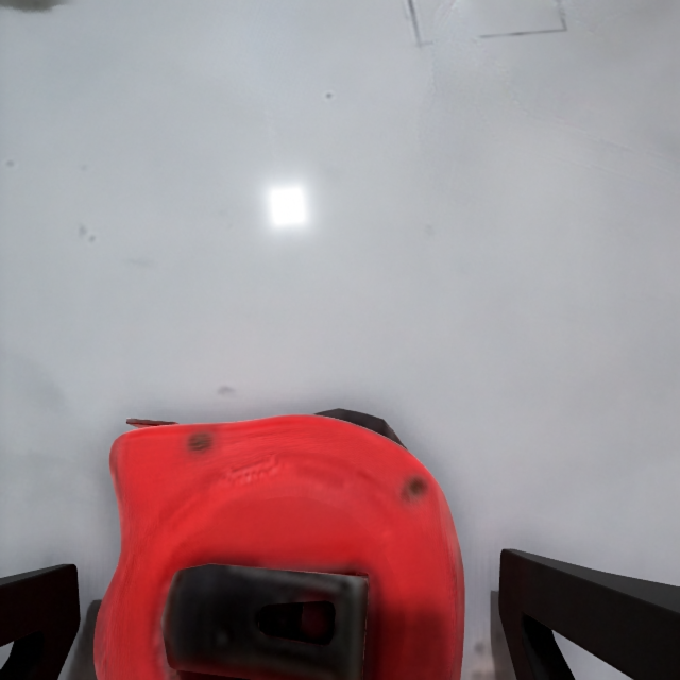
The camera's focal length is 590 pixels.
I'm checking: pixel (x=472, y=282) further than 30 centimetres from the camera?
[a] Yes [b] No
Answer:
[b] No
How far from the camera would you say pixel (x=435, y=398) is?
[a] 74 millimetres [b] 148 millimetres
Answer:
[b] 148 millimetres
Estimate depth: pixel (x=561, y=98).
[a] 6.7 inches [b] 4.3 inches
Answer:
[a] 6.7 inches
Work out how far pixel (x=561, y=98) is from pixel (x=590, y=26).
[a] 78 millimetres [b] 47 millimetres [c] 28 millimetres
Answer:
[c] 28 millimetres
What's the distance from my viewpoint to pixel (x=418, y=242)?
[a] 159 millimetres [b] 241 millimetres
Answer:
[a] 159 millimetres
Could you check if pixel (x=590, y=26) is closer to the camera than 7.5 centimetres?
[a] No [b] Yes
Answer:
[a] No
